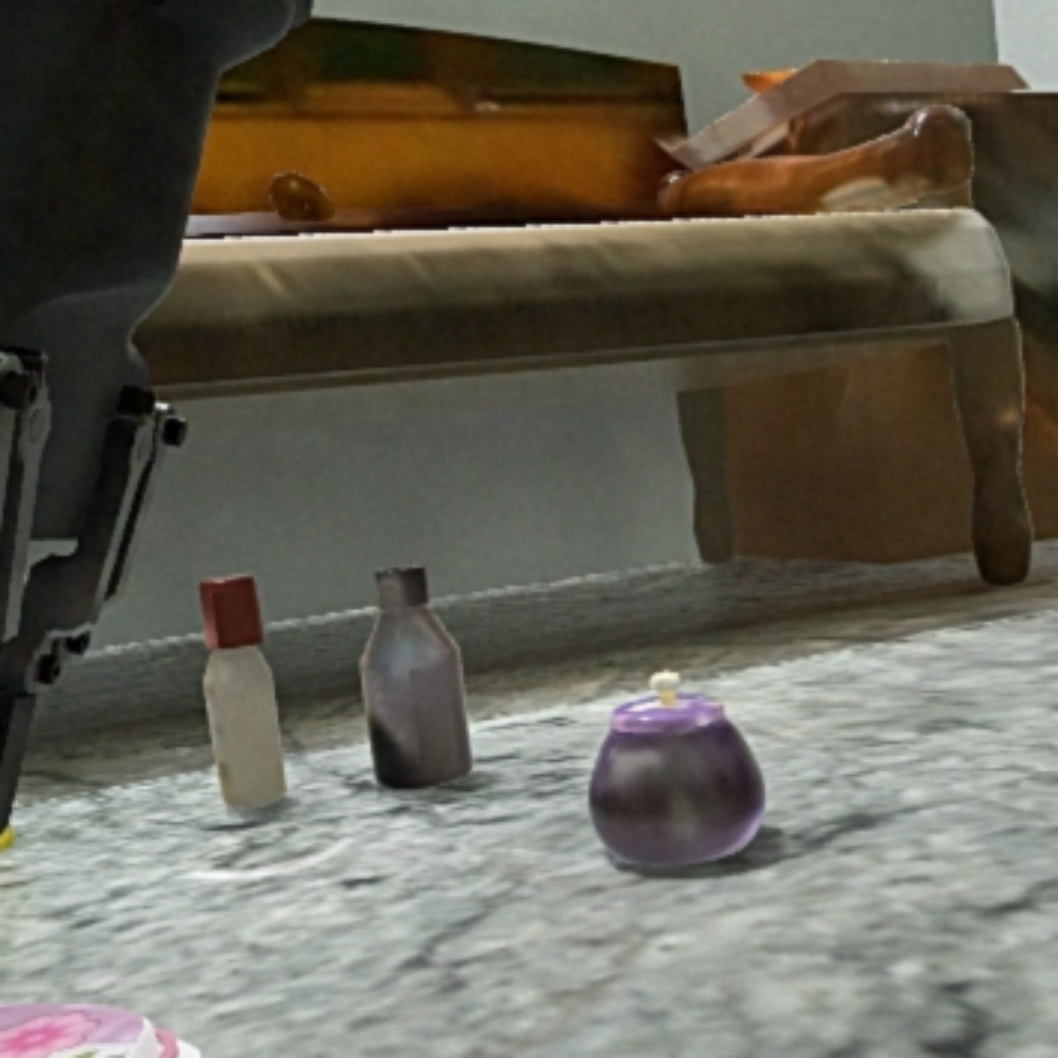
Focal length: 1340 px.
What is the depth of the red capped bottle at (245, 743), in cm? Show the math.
Physical size ≈ 10.4 cm
Opposite edges: (233, 648), (254, 806)
Size in the image = sqrt((254 - 233)^2 + (806 - 648)^2) = 159 px
Depth = focal length * physical size / size in the image = 1340 * 10.4 / 159 = 87.6 cm
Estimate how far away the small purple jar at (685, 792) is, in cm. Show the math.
Physical size ≈ 8.9 cm
Opposite edges: (588, 803), (764, 784)
Size in the image = sqrt((764 - 588)^2 + (803 - 784)^2) = 177 px
Depth = focal length * physical size / size in the image = 1340 * 8.9 / 177 = 67.4 cm
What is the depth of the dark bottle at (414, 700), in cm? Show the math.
Physical size ≈ 11.9 cm
Opposite edges: (404, 607), (424, 788)
Size in the image = sqrt((424 - 404)^2 + (788 - 607)^2) = 182 px
Depth = focal length * physical size / size in the image = 1340 * 11.9 / 182 = 87.6 cm
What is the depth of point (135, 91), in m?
0.21
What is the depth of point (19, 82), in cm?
20.6
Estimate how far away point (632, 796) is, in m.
0.66
